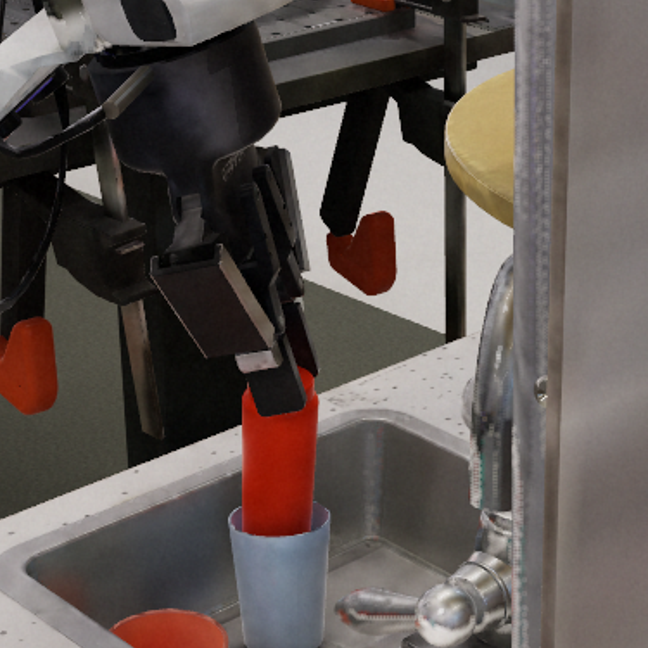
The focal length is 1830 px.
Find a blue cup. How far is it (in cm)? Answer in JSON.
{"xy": [287, 600], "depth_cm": 85.8}
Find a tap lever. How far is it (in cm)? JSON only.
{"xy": [484, 603], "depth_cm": 71.4}
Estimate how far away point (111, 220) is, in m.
0.971
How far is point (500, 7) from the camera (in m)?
1.209
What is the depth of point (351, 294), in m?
2.571
